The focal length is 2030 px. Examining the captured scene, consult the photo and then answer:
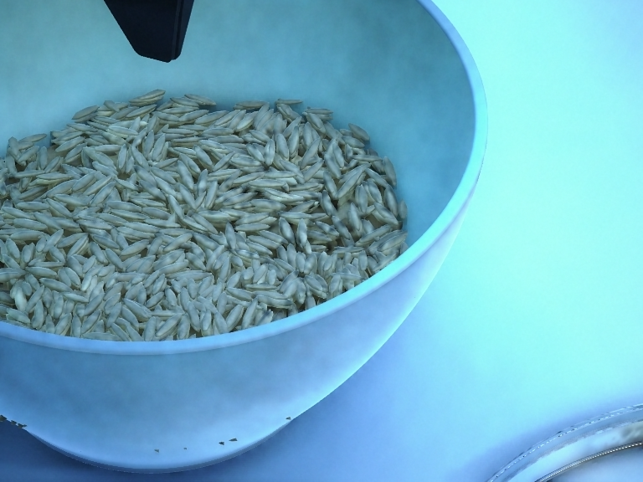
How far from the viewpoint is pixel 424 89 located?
19.32 inches

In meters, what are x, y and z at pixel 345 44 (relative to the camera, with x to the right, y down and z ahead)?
(0.006, -0.049, 0.511)

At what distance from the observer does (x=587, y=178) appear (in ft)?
1.83

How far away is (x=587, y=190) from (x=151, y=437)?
0.557 feet

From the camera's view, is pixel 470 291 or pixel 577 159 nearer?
pixel 470 291

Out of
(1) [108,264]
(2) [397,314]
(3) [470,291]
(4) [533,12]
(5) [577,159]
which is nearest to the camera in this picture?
(2) [397,314]

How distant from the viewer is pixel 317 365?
427 mm

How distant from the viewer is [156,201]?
0.51 m

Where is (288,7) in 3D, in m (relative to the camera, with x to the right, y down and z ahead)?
(-0.008, -0.059, 0.516)

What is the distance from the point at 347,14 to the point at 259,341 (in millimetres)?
126

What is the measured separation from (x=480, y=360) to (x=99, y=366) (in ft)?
0.43

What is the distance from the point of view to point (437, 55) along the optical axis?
0.48 m

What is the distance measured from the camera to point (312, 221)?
50.0 centimetres

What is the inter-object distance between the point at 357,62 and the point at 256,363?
0.12 meters

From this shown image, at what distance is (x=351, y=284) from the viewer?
18.83 inches

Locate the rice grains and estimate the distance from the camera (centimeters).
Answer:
[172, 250], 49.5 centimeters

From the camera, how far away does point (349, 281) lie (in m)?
0.48

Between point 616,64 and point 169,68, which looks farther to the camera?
point 616,64
